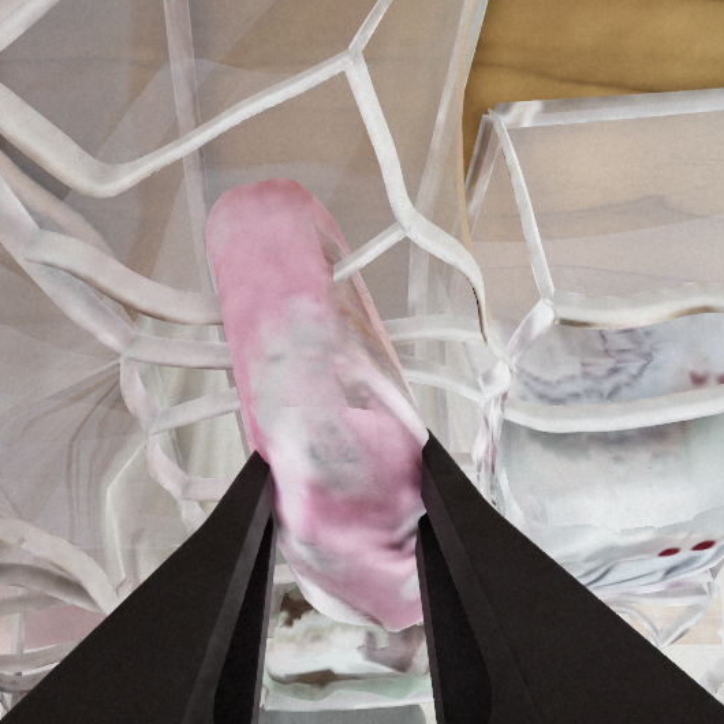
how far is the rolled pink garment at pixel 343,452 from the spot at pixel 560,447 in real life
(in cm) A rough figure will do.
11cm

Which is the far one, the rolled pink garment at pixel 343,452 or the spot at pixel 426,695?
the spot at pixel 426,695

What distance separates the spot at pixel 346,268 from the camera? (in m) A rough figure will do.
0.13m

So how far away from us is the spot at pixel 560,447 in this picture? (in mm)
193mm

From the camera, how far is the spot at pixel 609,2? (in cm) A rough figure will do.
16cm

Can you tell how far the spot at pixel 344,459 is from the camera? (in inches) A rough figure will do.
4in

